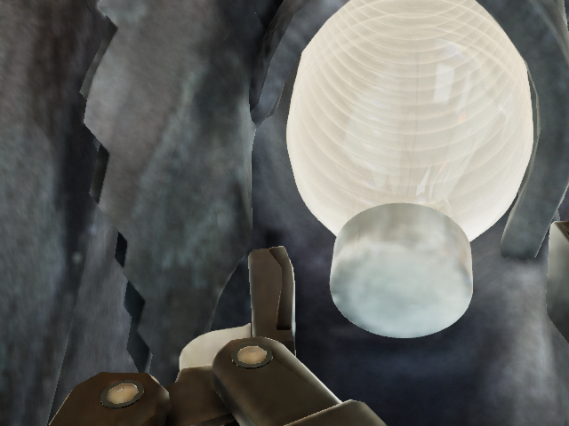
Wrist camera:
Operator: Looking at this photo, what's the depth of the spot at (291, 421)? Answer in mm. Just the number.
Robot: 103
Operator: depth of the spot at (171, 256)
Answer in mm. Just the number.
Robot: 163
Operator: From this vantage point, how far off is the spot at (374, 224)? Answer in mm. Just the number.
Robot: 170
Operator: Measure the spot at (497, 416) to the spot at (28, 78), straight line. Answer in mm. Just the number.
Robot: 120
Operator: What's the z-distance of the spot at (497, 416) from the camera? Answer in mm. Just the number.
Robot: 164
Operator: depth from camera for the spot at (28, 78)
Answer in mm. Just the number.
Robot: 176
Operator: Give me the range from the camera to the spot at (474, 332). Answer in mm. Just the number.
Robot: 183
